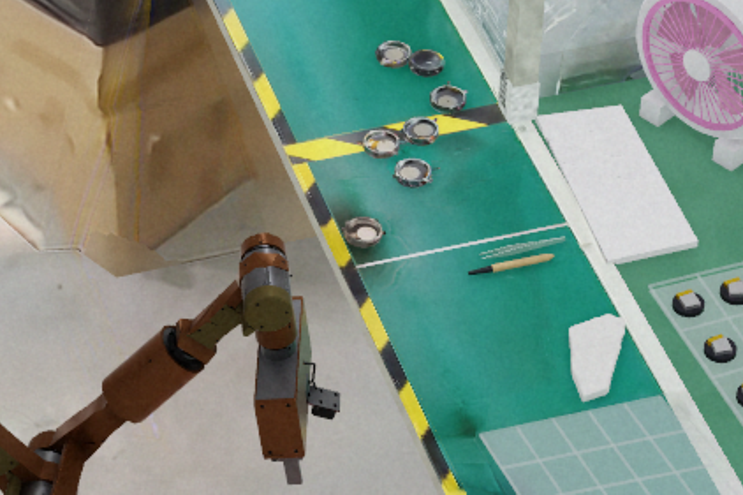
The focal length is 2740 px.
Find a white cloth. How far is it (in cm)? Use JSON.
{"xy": [590, 358], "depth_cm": 325.4}
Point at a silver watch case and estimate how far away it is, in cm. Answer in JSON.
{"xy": [361, 229], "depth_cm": 342.5}
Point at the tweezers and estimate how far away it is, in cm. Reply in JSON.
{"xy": [530, 247], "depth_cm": 340.9}
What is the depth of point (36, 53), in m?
4.245
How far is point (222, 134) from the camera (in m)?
4.328
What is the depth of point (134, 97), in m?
4.244
